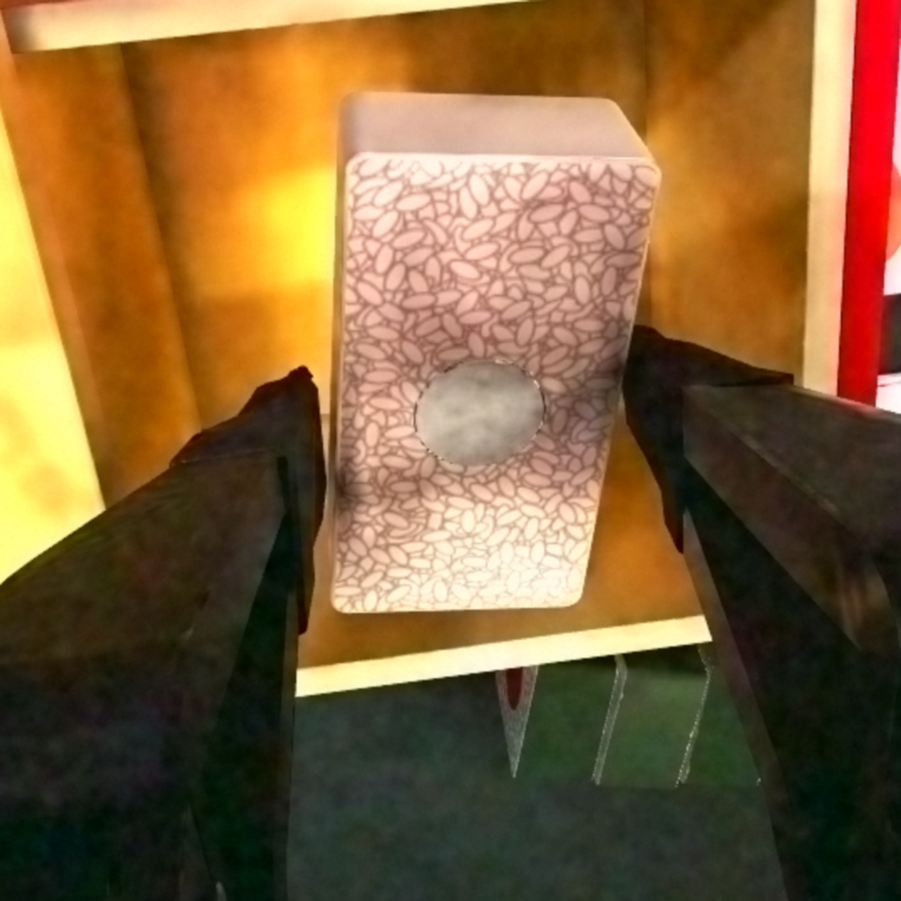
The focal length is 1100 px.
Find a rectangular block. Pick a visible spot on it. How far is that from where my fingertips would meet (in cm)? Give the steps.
Where the fingertips would meet: pixel (463, 374), depth: about 15.4 cm
Rectangular block: pixel (474, 506), depth: about 14.9 cm
Ahead = object depth - fingertip depth = 14.9 - 15.4 = -0.5 cm
Right of the fingertips: about 0.1 cm
Down from the fingertips: about 1.7 cm
Total distance = sqrt(ahead^2 + right^2 + down^2) = sqrt((-0.5)^2 + 0.1^2 + 1.7^2) = 1.8 cm
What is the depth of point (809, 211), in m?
0.155
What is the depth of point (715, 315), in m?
0.204
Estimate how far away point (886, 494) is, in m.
0.086
